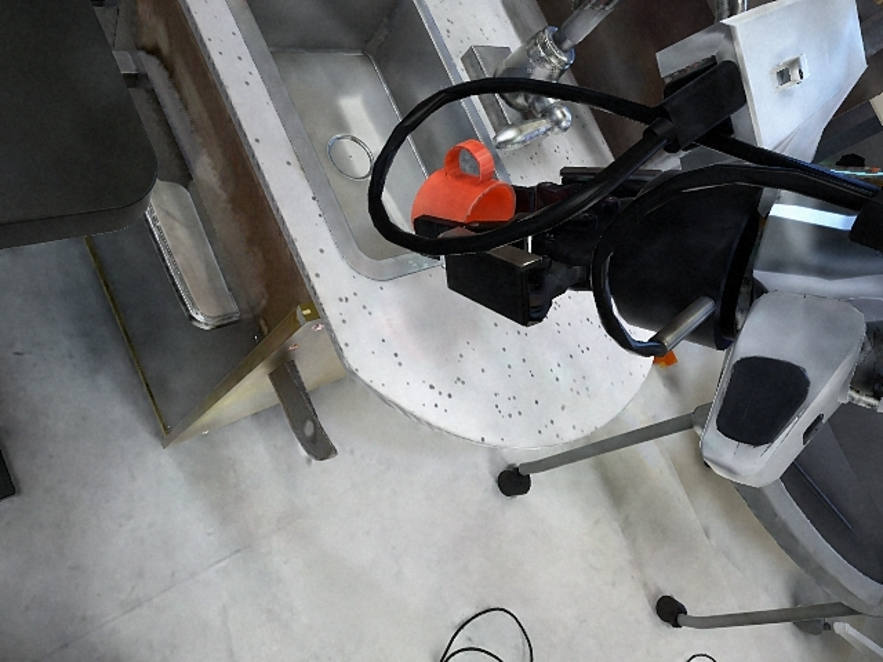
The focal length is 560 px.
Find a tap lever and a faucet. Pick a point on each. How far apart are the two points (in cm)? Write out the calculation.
Tap lever: at (553, 109), depth ≈ 45.7 cm
Faucet: at (566, 36), depth ≈ 42.9 cm
Gap across the image ≈ 4.5 cm
Depth gap = 45.7 − 42.9 = 2.8 cm
Straight-line distance = √(gap across the image² + depth gap²) = √(4.5² + 2.8²) = 5.3 cm
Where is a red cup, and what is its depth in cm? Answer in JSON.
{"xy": [494, 203], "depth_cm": 34.6}
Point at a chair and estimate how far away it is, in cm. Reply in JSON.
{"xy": [871, 647], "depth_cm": 137.6}
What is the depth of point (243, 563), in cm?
77.8
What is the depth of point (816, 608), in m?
0.960
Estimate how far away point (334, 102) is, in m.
0.480
